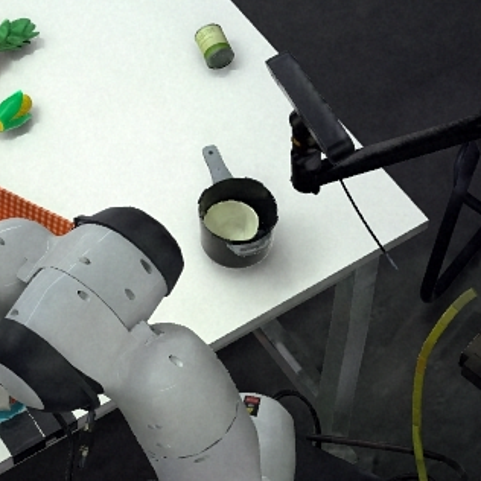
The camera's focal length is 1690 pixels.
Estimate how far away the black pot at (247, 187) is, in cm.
243.9
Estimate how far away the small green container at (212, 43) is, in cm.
270.4
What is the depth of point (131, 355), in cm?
159.6
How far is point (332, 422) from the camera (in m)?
2.890
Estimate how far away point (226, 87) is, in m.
2.682
